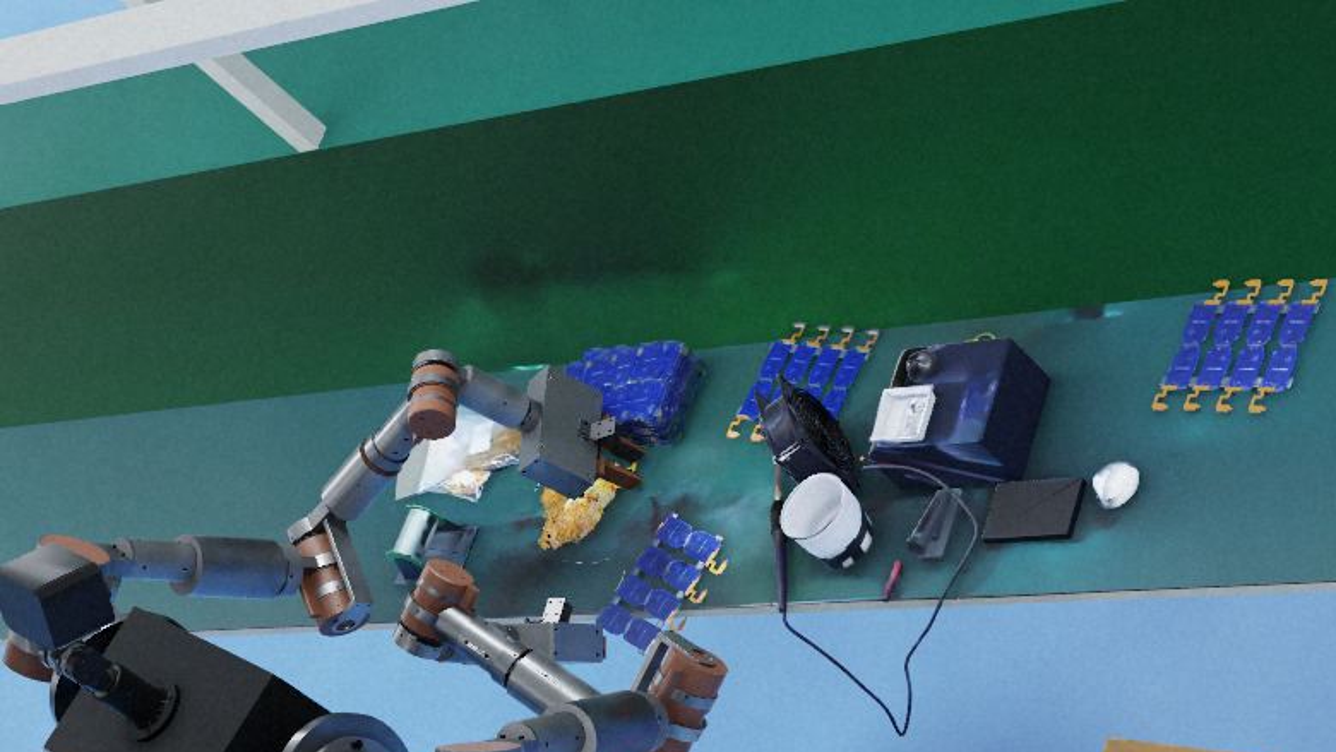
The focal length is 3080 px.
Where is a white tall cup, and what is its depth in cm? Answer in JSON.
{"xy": [821, 507], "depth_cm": 354.0}
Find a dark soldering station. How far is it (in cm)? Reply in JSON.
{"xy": [961, 437], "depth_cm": 338.5}
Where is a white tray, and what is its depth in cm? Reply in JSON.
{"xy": [896, 417], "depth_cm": 346.1}
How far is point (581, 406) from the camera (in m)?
3.768
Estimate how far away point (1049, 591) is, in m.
3.318
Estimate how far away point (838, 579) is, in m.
3.516
